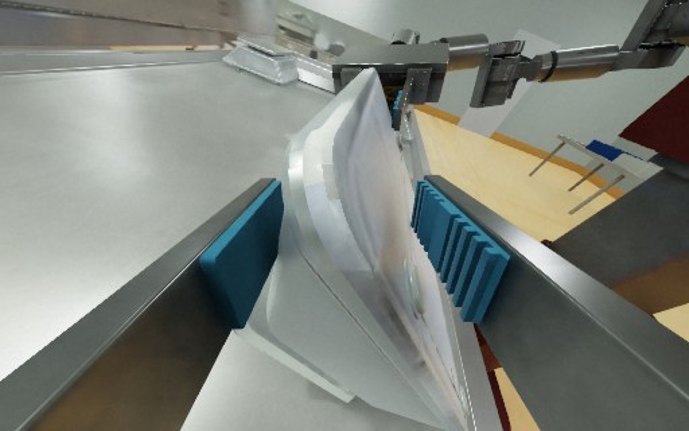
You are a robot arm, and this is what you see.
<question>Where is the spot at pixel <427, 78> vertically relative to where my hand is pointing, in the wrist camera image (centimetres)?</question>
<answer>Up 6.5 centimetres.</answer>
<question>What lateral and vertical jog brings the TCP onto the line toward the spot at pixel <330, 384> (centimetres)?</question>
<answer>Left 1.6 centimetres, down 19.2 centimetres.</answer>
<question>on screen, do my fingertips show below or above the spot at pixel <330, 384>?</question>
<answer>Above.</answer>
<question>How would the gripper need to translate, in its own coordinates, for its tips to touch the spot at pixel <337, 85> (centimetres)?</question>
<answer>Left 1.4 centimetres, up 6.3 centimetres, forward 26.5 centimetres.</answer>
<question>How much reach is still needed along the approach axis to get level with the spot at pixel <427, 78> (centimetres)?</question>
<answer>21.0 centimetres.</answer>
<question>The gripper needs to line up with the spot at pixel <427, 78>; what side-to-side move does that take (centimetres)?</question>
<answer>Right 9.3 centimetres.</answer>
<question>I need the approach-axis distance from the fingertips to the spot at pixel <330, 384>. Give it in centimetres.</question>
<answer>1.8 centimetres.</answer>
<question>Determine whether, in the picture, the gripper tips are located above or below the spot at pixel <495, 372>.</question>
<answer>Above.</answer>
